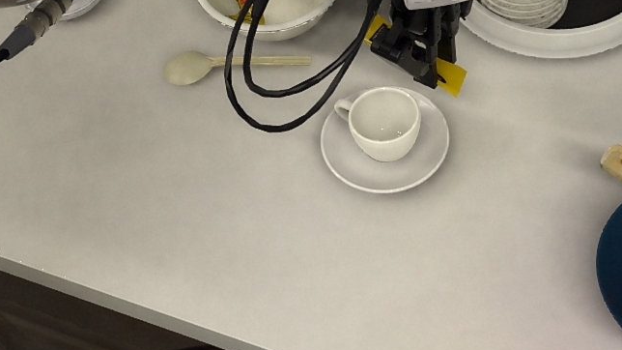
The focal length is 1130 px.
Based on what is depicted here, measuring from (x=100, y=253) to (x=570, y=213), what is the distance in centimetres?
42.0

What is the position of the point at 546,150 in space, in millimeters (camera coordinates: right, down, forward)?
(215, -23, 1027)

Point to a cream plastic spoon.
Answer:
(192,66)

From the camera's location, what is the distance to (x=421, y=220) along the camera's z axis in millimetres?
1002

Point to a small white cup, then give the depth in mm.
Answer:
(376,125), 1038 mm

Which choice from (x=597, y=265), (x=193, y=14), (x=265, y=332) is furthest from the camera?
(x=193, y=14)

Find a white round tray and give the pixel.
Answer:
(607,27)

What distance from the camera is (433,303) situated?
3.145ft

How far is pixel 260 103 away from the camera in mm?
1091

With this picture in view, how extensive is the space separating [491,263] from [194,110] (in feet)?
1.070

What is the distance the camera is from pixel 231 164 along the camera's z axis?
1057 mm

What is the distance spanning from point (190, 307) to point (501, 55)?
38.6 centimetres

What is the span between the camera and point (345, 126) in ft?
3.455

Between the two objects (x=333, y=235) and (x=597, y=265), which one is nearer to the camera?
(x=597, y=265)

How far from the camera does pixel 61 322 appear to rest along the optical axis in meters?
1.241

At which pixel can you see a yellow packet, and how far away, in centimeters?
(454,82), 97.2 centimeters

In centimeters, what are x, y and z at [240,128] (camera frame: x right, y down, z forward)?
(-6.8, -4.5, 107.9)

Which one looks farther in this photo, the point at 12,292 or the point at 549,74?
the point at 12,292

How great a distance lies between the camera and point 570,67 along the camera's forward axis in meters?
1.074

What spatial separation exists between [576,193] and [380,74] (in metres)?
0.225

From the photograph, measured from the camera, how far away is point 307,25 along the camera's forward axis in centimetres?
110.5
